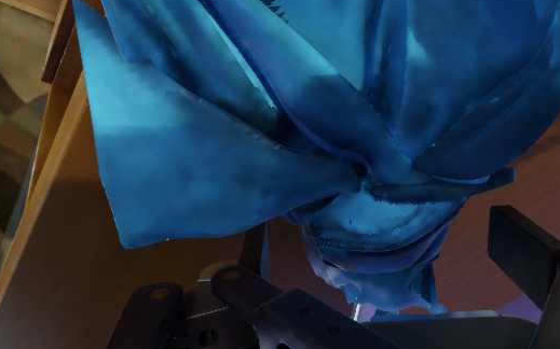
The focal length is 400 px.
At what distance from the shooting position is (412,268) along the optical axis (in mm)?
123

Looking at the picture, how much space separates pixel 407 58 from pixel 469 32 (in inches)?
0.44

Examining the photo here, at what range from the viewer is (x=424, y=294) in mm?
133

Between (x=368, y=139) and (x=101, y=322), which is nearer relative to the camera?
(x=368, y=139)

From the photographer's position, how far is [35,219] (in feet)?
0.50

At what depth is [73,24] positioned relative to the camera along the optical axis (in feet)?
1.58

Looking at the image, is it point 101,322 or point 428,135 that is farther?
point 101,322

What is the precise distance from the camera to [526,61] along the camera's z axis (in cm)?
6.8

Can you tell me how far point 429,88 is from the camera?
3.10 inches

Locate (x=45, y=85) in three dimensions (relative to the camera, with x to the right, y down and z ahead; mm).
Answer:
(-964, -367, 1678)

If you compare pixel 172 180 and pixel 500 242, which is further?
pixel 500 242

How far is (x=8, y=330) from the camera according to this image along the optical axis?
7.95 inches

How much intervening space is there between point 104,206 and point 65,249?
0.03 m

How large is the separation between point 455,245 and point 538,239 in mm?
144

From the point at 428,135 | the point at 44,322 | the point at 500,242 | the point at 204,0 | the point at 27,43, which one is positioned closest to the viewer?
the point at 204,0

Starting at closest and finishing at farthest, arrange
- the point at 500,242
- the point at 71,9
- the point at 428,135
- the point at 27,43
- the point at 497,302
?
the point at 428,135 < the point at 500,242 < the point at 497,302 < the point at 71,9 < the point at 27,43

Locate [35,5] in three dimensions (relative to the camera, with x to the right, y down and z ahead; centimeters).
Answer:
(-35.6, -24.6, 59.0)

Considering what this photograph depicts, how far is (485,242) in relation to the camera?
26.9 centimetres

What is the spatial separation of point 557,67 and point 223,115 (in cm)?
5.6

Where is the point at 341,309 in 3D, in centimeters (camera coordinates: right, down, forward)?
(4.4, 9.7, 29.2)

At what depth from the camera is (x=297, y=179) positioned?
88mm

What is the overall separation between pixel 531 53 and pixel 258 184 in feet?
0.18
